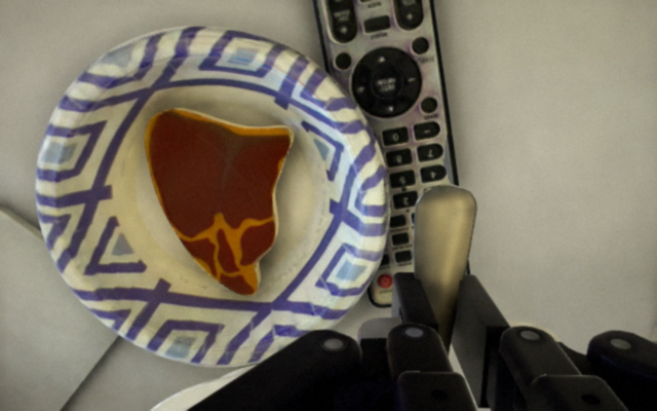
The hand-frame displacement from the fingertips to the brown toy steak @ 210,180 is 8.7 centimeters left, 1.8 centimeters up and 8.7 centimeters forward.
